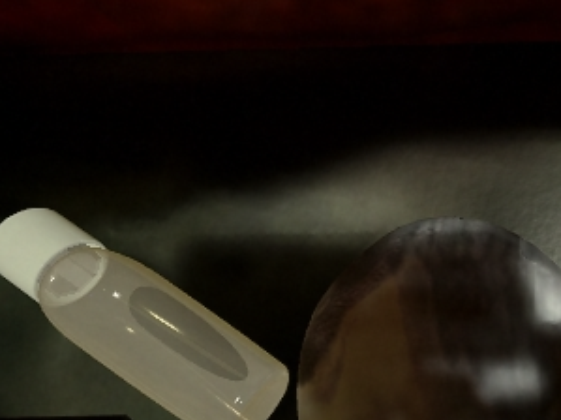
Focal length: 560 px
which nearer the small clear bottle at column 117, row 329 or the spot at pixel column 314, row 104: the small clear bottle at column 117, row 329
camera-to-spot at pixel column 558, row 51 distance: 17 centimeters
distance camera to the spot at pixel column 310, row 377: 13 centimeters
